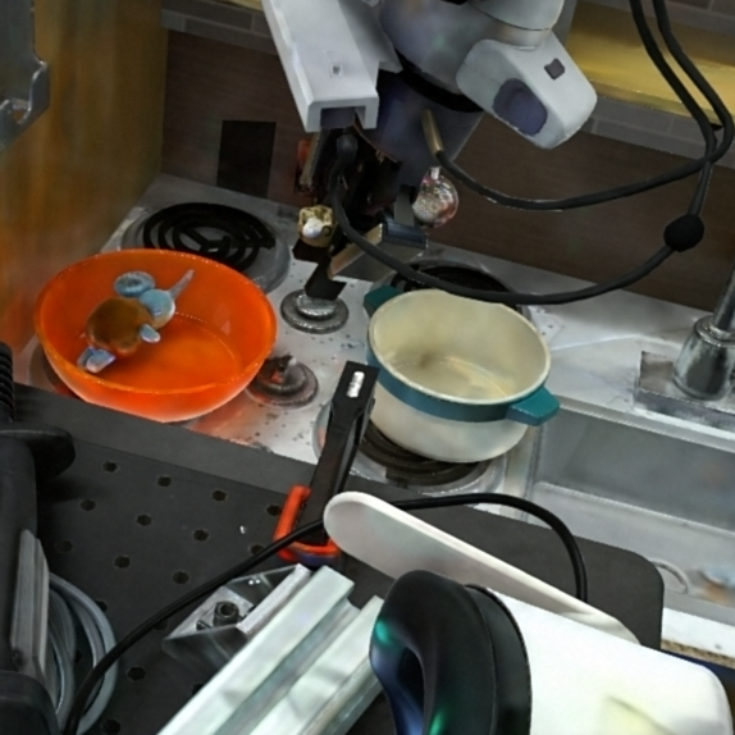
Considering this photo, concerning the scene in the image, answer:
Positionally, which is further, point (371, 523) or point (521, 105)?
point (521, 105)

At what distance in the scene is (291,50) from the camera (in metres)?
0.65

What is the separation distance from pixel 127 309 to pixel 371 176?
20.6 cm

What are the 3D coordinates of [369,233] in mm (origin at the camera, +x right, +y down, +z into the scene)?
(1, -77, 729)

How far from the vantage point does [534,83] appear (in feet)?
2.19

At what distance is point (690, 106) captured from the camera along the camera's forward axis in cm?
54.9

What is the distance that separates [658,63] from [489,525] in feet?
0.73

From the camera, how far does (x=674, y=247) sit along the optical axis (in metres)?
0.54

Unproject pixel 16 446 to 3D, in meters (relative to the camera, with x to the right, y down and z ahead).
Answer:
(-0.141, 0.032, 0.514)

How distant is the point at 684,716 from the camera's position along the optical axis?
0.32 meters

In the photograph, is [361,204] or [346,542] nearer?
[346,542]

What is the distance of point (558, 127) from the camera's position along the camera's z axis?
67.1cm

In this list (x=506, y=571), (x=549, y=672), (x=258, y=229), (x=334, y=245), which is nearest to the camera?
(x=549, y=672)

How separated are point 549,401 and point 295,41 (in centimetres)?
29.8

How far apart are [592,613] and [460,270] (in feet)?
2.25

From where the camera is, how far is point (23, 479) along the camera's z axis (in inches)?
19.57

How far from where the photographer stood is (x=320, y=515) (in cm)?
53.6
